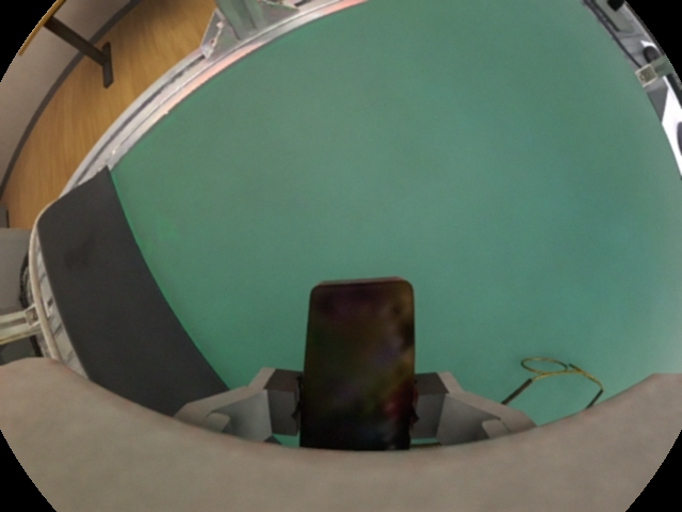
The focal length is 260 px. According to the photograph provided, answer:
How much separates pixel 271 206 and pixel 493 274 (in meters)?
0.171

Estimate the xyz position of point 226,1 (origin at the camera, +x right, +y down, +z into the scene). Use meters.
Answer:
(-0.091, -0.202, 0.125)

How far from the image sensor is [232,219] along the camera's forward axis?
0.592ft

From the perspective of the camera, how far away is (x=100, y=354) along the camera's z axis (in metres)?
0.148

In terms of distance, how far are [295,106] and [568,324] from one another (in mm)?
300

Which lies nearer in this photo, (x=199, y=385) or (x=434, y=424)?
(x=434, y=424)

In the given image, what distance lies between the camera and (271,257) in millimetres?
180

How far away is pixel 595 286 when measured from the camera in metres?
0.169

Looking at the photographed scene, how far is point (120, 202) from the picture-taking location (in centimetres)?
18.5

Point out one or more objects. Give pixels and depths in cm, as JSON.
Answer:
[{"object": "black rectangular slab", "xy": [339, 386], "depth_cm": 7.2}]

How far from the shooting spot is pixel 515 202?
17.1 centimetres

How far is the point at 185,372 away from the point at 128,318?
7.0cm

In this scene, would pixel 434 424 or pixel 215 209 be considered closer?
pixel 434 424

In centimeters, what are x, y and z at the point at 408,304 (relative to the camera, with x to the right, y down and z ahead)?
(1.8, 1.3, 6.9)

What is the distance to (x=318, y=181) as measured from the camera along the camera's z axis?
17.7 centimetres

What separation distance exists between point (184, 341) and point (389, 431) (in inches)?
7.20

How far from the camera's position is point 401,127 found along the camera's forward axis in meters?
0.174
